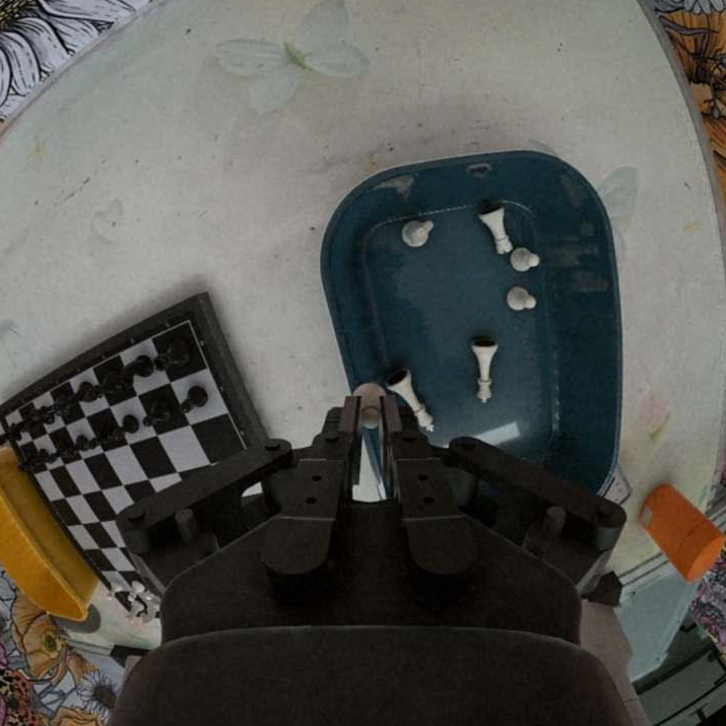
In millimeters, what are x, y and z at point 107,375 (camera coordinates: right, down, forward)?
(-199, 9, 238)

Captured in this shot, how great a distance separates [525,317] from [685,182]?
213 millimetres

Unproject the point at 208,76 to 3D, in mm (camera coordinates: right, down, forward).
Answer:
(-115, -211, 198)

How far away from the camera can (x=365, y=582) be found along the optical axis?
0.198ft

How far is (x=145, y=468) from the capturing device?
26.8cm

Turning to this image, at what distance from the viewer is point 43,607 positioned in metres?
0.30

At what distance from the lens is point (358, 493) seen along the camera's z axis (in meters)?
0.29

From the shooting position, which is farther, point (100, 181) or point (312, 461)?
point (100, 181)

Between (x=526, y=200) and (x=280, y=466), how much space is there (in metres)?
0.22

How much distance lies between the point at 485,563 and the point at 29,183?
0.42 metres

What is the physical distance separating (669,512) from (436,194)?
1.189 feet

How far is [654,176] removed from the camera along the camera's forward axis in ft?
0.68

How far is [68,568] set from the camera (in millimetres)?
289

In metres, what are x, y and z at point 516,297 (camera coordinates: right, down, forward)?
(0.103, -0.044, 0.230)

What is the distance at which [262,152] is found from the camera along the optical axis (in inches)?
8.53

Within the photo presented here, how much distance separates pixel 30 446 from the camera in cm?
26.9

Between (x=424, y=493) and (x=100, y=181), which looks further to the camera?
(x=100, y=181)

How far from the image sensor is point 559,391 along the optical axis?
0.835 ft

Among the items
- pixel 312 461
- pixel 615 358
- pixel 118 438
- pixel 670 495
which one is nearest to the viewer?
pixel 312 461

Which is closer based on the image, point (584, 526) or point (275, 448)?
point (584, 526)

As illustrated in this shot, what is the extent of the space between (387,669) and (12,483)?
1.534 ft

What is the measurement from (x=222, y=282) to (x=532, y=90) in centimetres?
26.7

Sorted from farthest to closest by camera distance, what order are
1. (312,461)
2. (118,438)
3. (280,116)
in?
(118,438)
(280,116)
(312,461)
